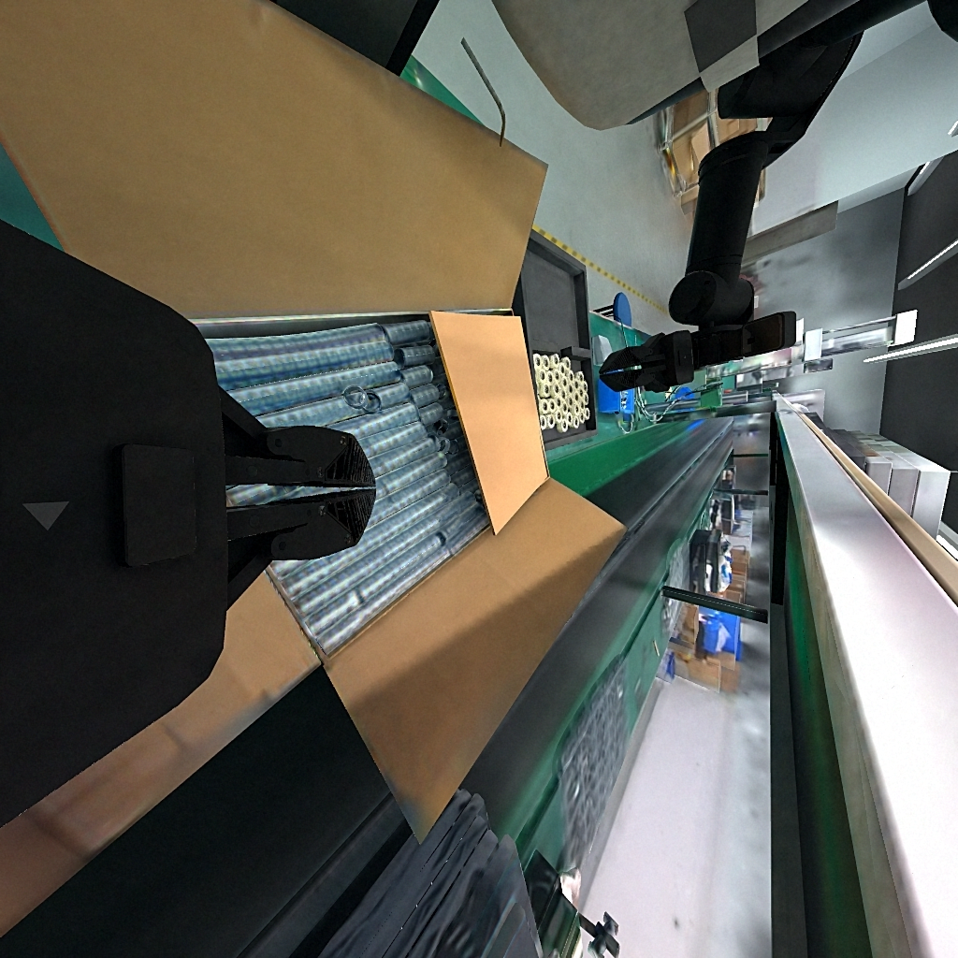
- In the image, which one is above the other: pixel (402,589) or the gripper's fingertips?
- the gripper's fingertips
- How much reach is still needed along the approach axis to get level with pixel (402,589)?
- 75 mm
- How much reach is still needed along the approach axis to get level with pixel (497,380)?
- 148 mm
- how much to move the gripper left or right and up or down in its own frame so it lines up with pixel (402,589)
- 4 mm left, then 98 mm down
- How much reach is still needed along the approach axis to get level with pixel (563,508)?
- 215 mm
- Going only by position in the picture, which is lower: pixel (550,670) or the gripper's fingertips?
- pixel (550,670)
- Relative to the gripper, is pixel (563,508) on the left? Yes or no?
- no
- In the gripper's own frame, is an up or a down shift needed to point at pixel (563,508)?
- down
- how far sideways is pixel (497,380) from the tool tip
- 83 mm right
